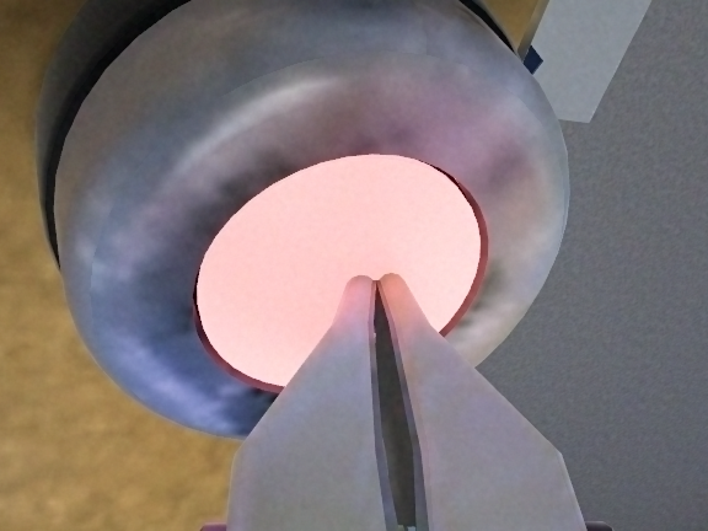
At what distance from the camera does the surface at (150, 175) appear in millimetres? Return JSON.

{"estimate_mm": 102}

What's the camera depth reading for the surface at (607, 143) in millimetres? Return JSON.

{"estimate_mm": 1850}

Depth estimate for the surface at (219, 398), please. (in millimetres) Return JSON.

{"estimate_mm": 125}

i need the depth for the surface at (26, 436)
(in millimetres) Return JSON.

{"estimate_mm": 170}

